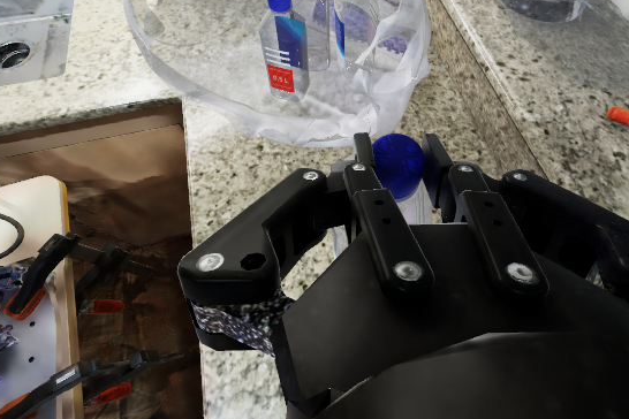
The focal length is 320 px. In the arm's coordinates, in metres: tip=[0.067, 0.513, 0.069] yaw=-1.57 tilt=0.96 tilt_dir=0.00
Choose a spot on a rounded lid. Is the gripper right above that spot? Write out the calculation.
Rounded lid: pixel (537, 12)
Where the gripper would land: (366, 233)
Error right in the image ≈ 0.261 m
Error up in the image ≈ 0.330 m
Image right, in the arm's axes = (cos(yaw), sin(yaw)) = (cos(-1.57), sin(-1.57)) = (0.001, -1.000)
Image up, in the arm's axes = (-sin(yaw), cos(yaw)) = (1.000, 0.001)
Move = error right * image right + error up * image up = 0.261 * (0.001, -1.000) + 0.330 * (1.000, 0.001) = (0.330, -0.261) m
Target = tip + move = (0.067, 0.513) + (0.330, -0.261) = (0.397, 0.252) m
Length of the move = sqrt(0.330^2 + (-0.261)^2) = 0.421 m
Lined up (within 0.02 m)? 0.421 >= 0.02, so no
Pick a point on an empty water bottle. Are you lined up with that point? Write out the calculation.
Empty water bottle: pixel (289, 70)
Where the gripper would land: (366, 233)
Error right in the image ≈ -0.103 m
Error up in the image ≈ 0.268 m
Image right, in the arm's axes = (cos(yaw), sin(yaw)) = (cos(-1.57), sin(-1.57)) = (0.001, -1.000)
Image up, in the arm's axes = (-sin(yaw), cos(yaw)) = (1.000, 0.001)
Move = error right * image right + error up * image up = -0.103 * (0.001, -1.000) + 0.268 * (1.000, 0.001) = (0.268, 0.103) m
Target = tip + move = (0.067, 0.513) + (0.268, 0.103) = (0.335, 0.616) m
Length of the move = sqrt(0.268^2 + 0.103^2) = 0.287 m
Lined up (within 0.02 m)? 0.287 >= 0.02, so no
